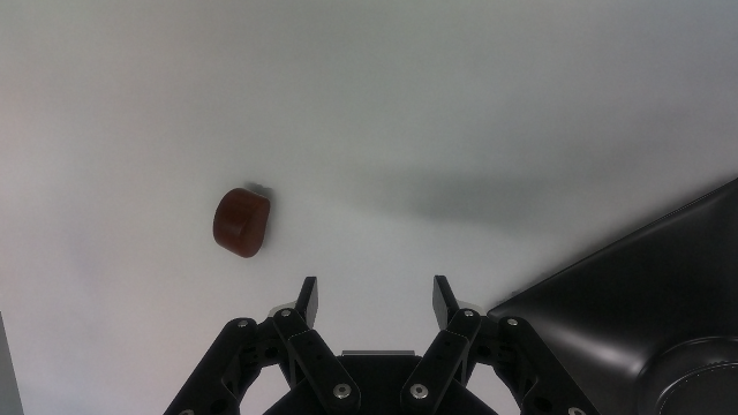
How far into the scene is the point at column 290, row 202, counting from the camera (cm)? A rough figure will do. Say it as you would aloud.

thirty-two centimetres

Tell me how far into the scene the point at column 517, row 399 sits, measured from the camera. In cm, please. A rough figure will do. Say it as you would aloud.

fourteen centimetres

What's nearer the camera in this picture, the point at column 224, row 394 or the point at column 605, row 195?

the point at column 224, row 394

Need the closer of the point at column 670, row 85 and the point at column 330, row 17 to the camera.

the point at column 670, row 85

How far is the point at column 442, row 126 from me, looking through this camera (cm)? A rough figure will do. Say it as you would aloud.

twenty-seven centimetres

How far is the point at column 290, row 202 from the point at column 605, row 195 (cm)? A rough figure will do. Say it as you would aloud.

twenty-six centimetres

